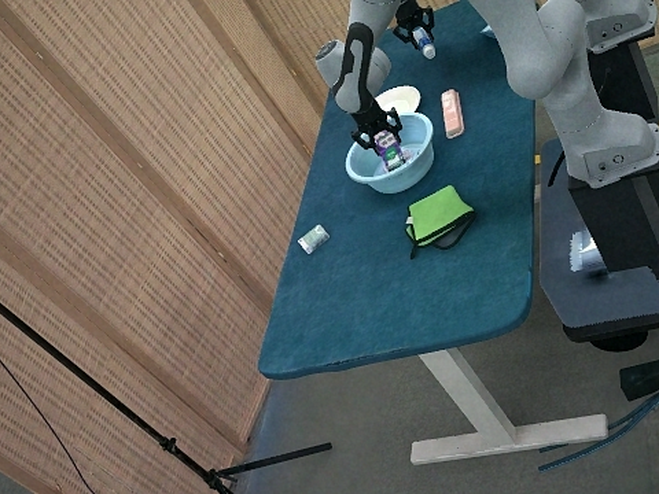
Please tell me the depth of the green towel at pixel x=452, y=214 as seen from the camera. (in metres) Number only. 2.08
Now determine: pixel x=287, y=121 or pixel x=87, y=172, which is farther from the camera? pixel x=287, y=121
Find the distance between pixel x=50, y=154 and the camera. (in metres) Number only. 2.51
